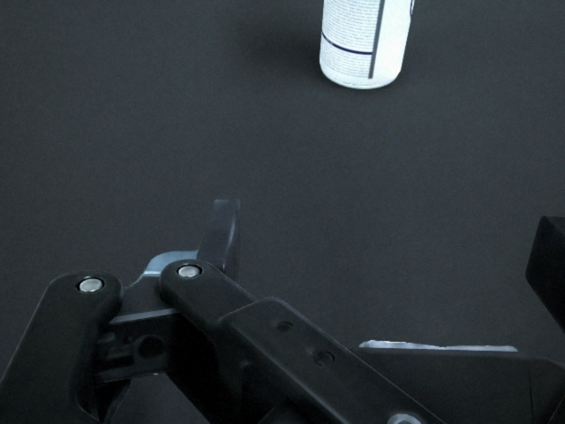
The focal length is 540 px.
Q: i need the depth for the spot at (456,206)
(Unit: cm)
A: The camera is 30.4 centimeters from the spot at (456,206).
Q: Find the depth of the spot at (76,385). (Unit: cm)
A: 8.3 centimeters, roughly.
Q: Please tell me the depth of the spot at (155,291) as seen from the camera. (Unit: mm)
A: The spot at (155,291) sits about 116 millimeters away.
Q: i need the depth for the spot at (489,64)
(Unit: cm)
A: I'd say 40.9 centimeters.
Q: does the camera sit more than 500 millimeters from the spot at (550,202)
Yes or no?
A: No
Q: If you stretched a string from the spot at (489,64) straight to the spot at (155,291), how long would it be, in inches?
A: Around 14.5 inches, point to point.
